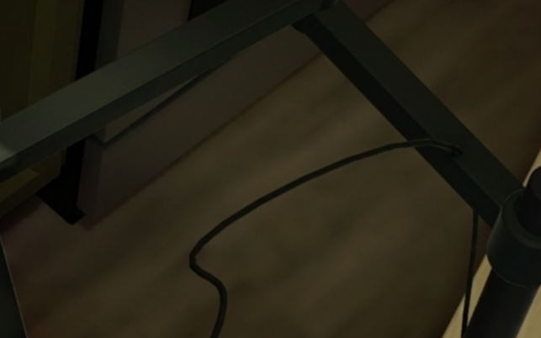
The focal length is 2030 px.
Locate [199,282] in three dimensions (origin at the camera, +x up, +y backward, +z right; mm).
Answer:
(-136, -2433, -85)

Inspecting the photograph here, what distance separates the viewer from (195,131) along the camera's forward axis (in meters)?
2.477

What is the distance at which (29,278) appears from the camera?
7.868ft

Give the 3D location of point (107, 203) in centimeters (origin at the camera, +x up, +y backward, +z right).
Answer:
(-4.1, -240.9, -19.4)

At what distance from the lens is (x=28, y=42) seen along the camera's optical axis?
6.898ft

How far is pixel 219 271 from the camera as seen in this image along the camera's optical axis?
244.6cm

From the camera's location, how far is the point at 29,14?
2066 mm

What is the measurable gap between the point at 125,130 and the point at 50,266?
0.204 m

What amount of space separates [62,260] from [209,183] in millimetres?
221

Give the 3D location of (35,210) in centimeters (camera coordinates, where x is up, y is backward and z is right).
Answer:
(-5.0, -246.0, -28.5)

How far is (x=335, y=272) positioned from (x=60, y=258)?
335mm

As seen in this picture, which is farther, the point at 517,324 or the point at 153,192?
the point at 153,192

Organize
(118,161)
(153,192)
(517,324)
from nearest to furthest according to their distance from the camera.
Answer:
(517,324) < (118,161) < (153,192)

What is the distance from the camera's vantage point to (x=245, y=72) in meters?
2.479

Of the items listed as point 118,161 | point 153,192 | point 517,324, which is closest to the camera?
point 517,324

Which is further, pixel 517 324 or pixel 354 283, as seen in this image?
pixel 354 283

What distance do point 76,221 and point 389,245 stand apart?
0.389m

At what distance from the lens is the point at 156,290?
2.416 meters

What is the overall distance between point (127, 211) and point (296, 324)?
254 millimetres

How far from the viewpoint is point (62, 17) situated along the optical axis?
208.7 centimetres

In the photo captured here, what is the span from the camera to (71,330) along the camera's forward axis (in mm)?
2364

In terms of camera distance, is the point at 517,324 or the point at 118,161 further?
the point at 118,161

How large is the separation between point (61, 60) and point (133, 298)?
375 mm
